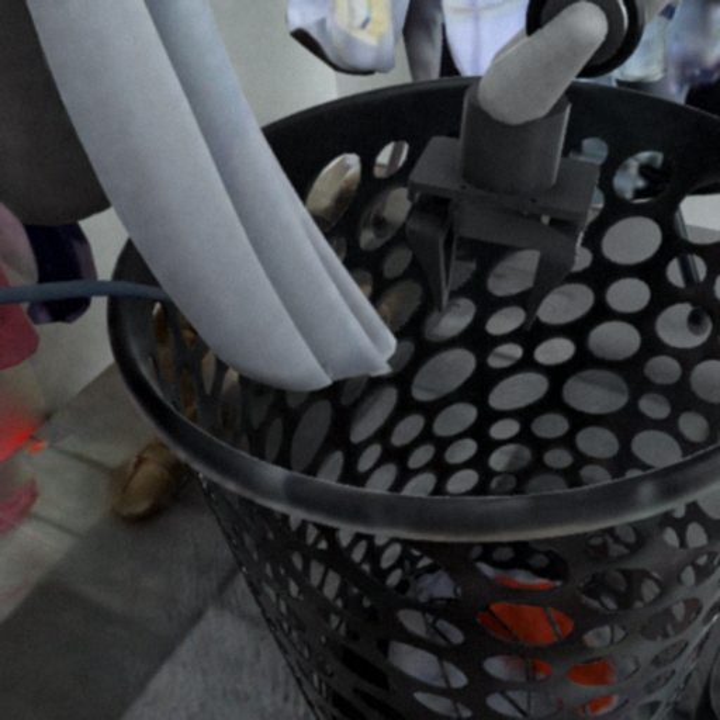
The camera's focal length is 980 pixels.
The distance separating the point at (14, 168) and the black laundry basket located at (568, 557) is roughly 29.5 cm.
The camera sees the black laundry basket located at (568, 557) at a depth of 45.7 cm.
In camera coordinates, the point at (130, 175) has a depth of 29.8 cm.
